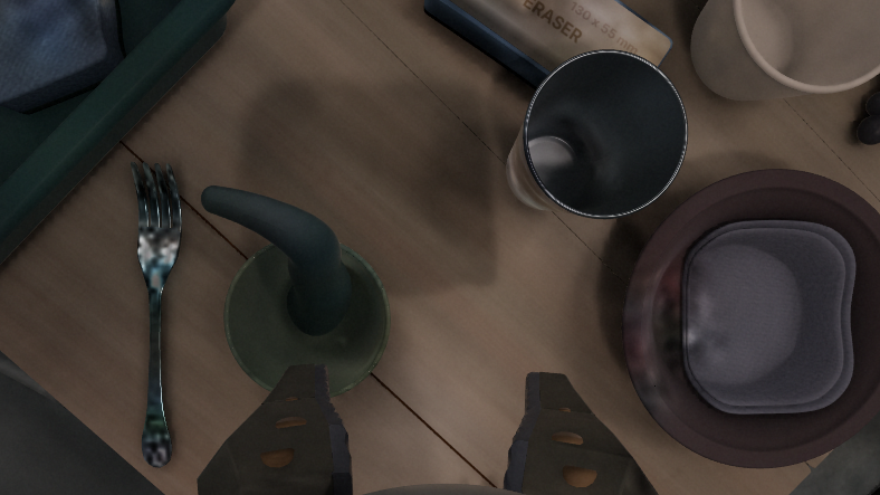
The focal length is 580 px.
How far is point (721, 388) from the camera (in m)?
0.348
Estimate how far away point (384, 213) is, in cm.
35.1
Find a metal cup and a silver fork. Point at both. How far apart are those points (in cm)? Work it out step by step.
Metal cup: pixel (590, 148), depth ≈ 33.3 cm
Silver fork: pixel (159, 447), depth ≈ 35.3 cm
Offset across the image ≈ 31.4 cm
Depth offset = 35.3 − 33.3 = 2.0 cm
Distance = √(offset across the image² + depth offset²) = √(31.4² + 2.0²) = 31.5 cm
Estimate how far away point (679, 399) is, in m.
0.330
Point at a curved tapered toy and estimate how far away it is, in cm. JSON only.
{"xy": [309, 262], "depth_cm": 23.1}
